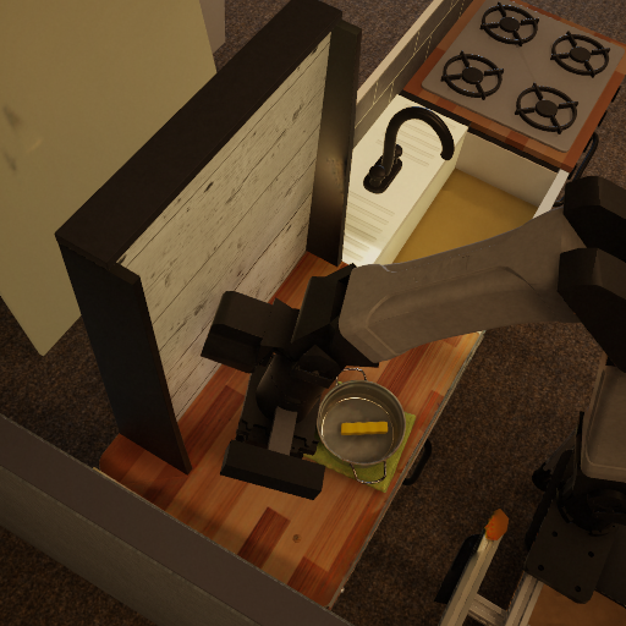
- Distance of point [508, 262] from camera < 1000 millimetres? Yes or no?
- yes
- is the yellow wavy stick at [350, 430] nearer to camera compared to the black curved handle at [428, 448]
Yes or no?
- yes
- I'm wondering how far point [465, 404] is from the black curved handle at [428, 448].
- Close to 366 millimetres.
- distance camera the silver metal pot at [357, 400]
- Its depth is about 895 millimetres.
